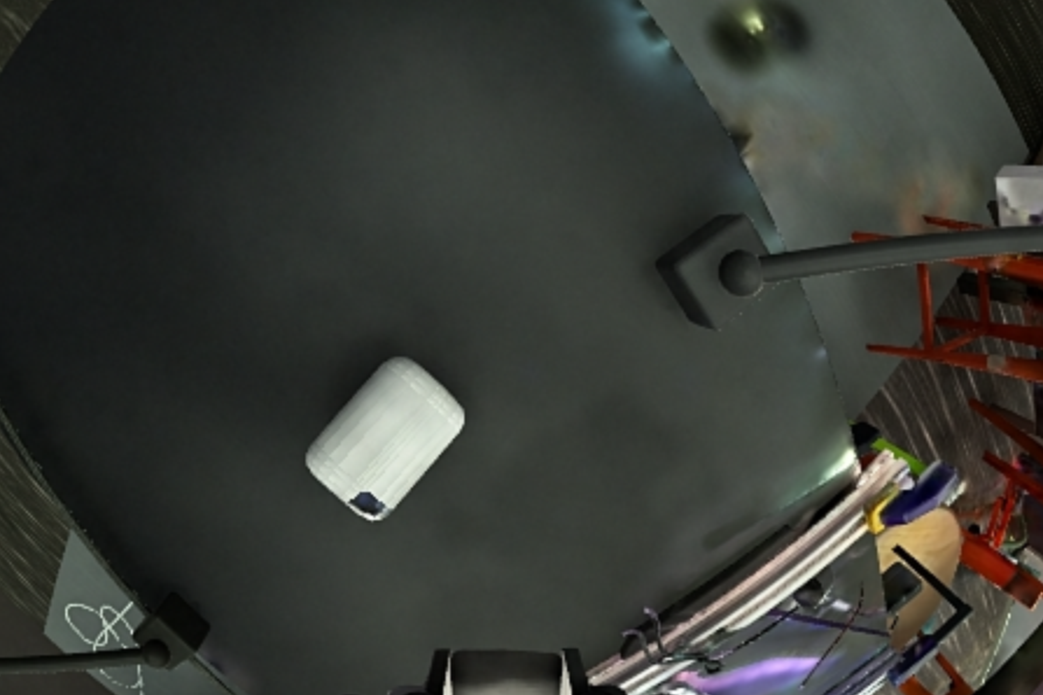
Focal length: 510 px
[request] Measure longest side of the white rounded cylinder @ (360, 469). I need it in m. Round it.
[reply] About 0.08 m
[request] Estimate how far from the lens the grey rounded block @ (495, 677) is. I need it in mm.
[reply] About 170 mm
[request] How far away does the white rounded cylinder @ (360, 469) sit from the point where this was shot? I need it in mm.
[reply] About 243 mm
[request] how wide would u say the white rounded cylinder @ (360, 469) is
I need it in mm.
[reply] About 54 mm
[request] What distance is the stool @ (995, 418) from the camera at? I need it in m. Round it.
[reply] About 1.08 m
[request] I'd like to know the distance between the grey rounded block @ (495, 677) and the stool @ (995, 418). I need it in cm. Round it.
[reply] About 184 cm
